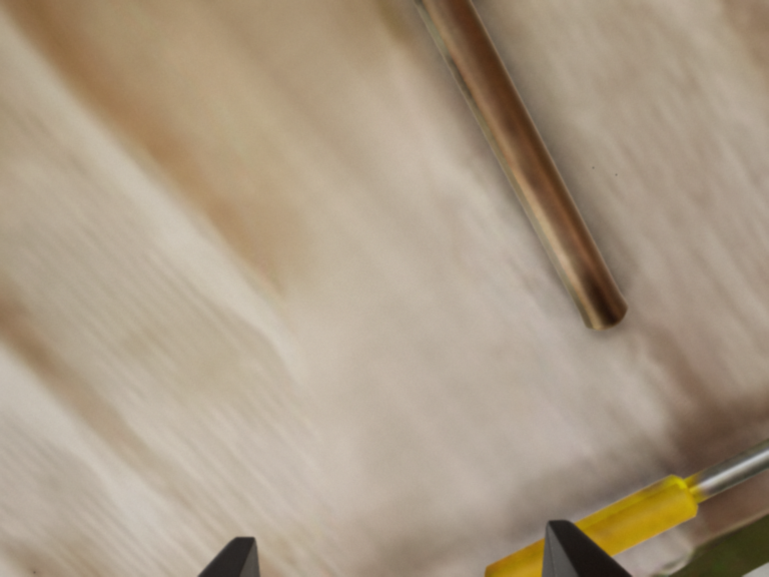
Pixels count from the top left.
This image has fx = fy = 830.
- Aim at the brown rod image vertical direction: up
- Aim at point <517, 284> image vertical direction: up
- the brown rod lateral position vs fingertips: right by 0.027 m
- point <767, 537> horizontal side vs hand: right
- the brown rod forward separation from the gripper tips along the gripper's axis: 0.061 m
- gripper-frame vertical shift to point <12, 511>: down by 0.045 m
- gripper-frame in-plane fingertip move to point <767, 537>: right by 0.085 m, down by 0.050 m
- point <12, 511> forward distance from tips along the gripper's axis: 0.065 m
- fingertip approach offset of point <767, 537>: 0.060 m
